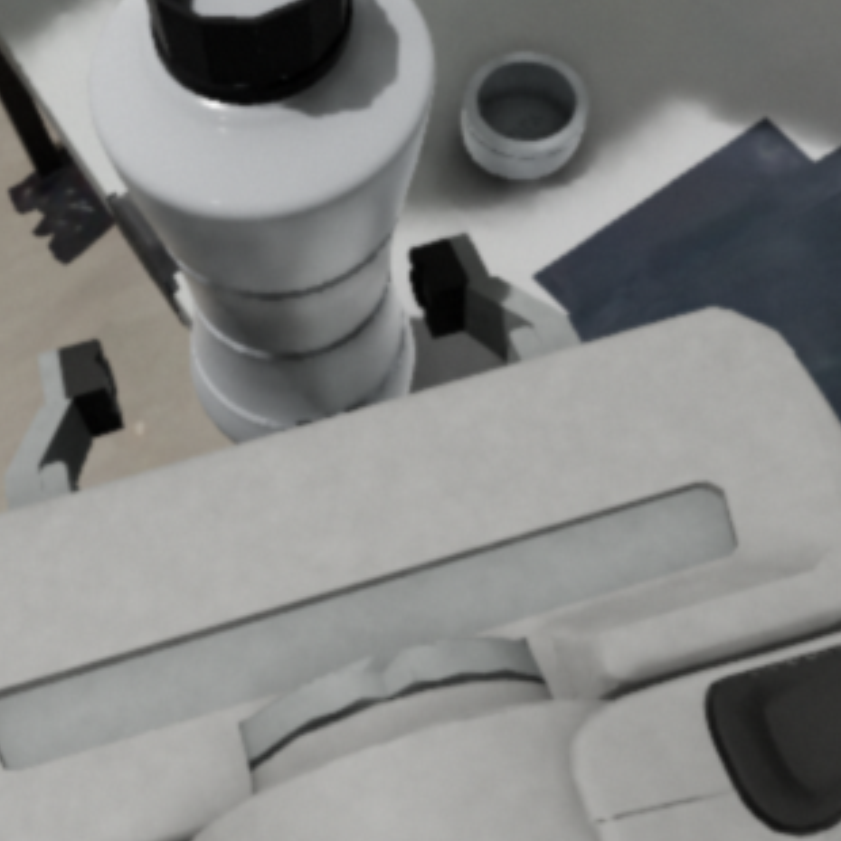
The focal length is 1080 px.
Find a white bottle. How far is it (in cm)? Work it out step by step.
Pixel: (280, 99)
Endpoints: (133, 200), (433, 85)
Size in pixels = sqrt((433 - 133)^2 + (200 - 85)^2) = 321 px
Physical size ≈ 5.9 cm
Depth = focal length * physical size / size in pixels = 1080 * 5.9 / 321 = 19.9 cm
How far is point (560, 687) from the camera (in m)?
0.185
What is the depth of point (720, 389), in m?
0.214
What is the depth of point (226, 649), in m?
0.200
